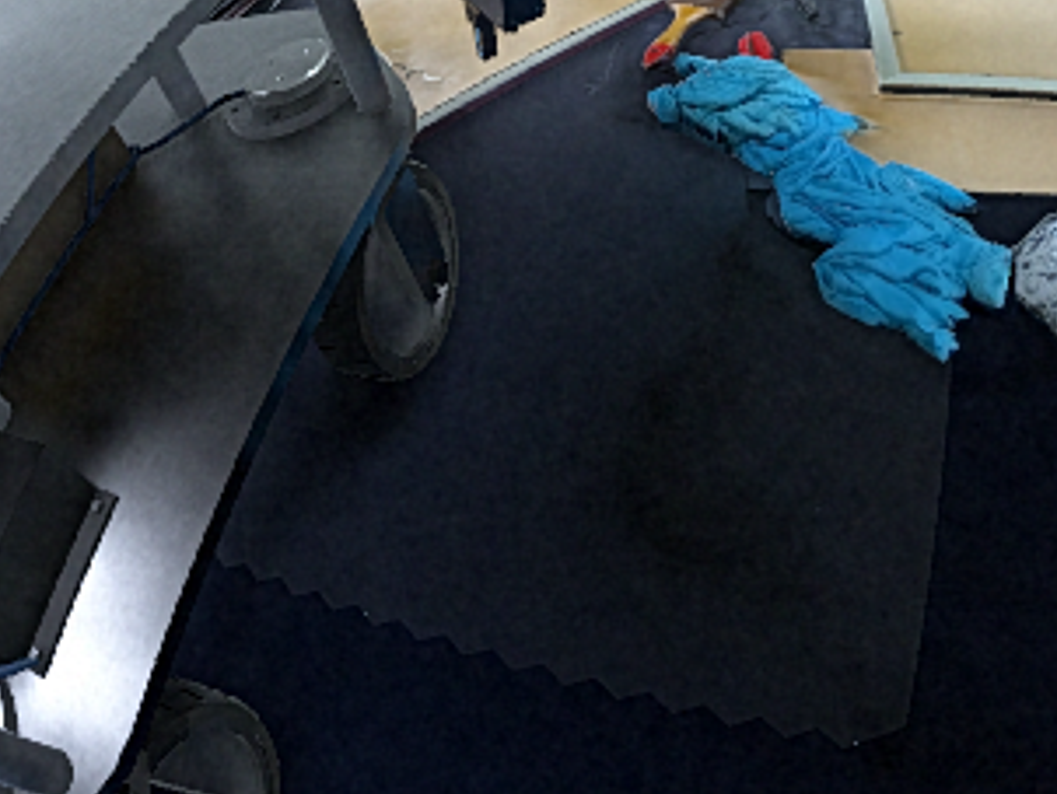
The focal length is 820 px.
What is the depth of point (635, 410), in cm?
58.6
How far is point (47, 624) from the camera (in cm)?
25.2
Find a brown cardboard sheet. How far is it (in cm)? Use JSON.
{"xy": [943, 138], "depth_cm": 71.9}
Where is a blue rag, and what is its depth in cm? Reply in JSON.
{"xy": [925, 267], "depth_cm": 61.4}
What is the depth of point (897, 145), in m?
0.719
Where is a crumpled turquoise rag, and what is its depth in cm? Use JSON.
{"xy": [701, 106], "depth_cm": 73.5}
